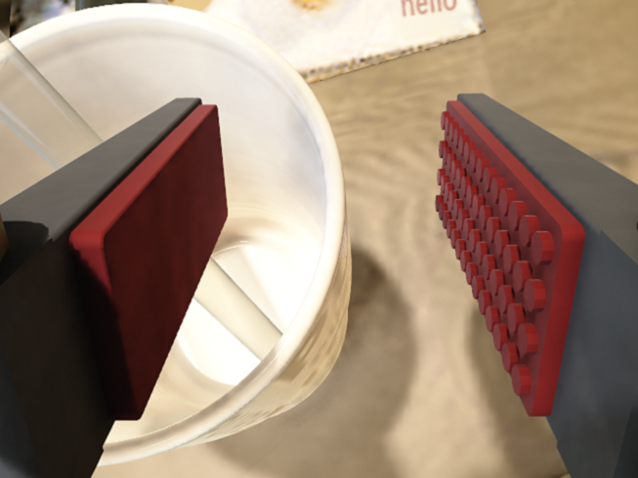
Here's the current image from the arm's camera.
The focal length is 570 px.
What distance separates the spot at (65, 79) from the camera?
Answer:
13.2cm
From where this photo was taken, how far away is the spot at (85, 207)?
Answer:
5.4cm
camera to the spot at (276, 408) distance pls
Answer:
13.4cm
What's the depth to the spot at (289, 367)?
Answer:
10.2cm
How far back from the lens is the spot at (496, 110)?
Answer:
8.7cm
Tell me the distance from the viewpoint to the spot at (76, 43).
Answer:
12.4cm
